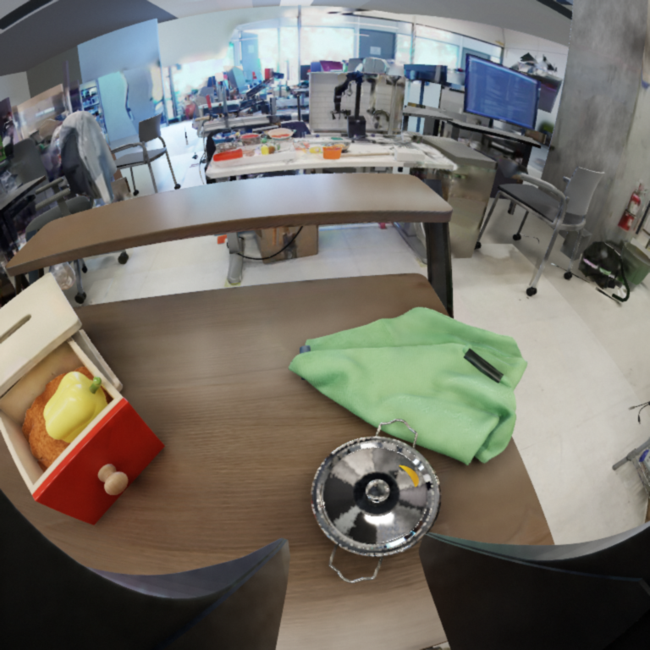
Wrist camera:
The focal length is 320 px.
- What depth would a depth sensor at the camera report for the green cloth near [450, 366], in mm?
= 327
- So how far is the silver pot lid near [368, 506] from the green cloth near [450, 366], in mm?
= 183
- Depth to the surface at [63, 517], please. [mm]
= 196
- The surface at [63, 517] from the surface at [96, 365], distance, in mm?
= 168
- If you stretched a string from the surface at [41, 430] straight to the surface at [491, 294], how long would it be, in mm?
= 1832
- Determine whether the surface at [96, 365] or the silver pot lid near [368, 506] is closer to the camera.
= silver pot lid near [368, 506]
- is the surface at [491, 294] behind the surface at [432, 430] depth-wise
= Yes.
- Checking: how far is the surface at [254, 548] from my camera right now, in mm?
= 207
